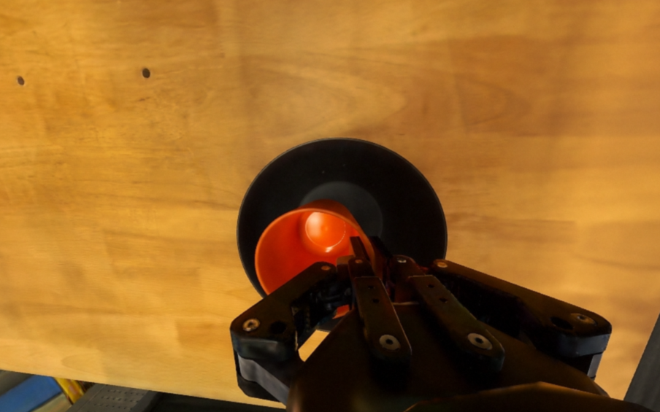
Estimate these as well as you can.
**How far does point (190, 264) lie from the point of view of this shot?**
around 27.9 cm

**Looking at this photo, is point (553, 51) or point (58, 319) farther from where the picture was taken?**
point (58, 319)

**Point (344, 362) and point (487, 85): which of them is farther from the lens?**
point (487, 85)

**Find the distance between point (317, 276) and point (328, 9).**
around 23.2 cm

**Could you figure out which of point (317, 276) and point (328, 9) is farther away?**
point (328, 9)

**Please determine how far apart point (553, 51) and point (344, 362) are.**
around 28.7 cm

